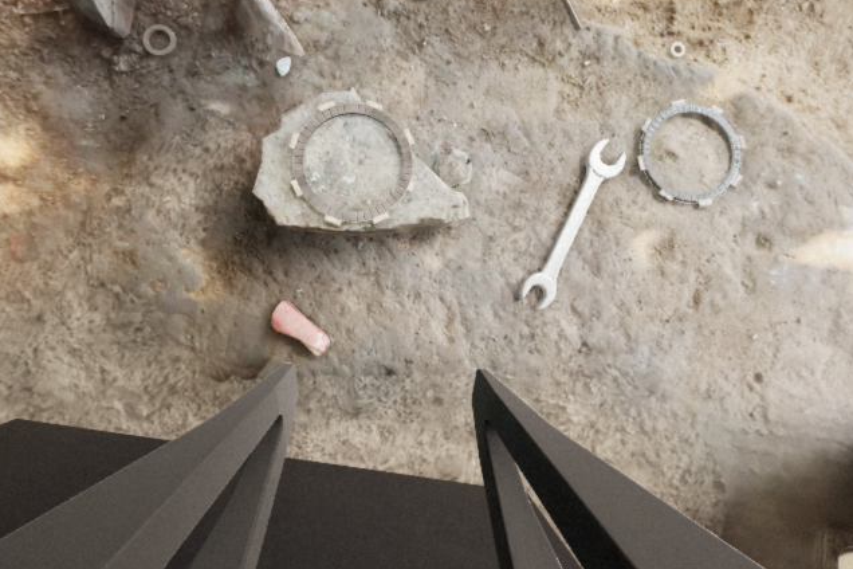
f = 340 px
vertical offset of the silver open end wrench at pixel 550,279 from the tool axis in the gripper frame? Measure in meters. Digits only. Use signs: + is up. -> -0.096
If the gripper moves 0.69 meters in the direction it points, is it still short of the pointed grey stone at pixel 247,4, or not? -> no
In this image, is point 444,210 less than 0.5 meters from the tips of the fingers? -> yes
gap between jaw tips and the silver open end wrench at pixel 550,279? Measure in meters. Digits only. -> 0.319
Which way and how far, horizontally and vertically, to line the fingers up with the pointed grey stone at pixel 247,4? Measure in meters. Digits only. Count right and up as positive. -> (-0.153, 0.172)
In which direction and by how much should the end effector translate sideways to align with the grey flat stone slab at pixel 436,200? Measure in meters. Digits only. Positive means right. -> 0.043
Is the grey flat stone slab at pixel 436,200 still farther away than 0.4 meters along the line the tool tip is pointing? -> no
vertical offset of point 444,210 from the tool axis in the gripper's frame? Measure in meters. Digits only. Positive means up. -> -0.016
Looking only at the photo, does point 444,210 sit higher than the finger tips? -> yes
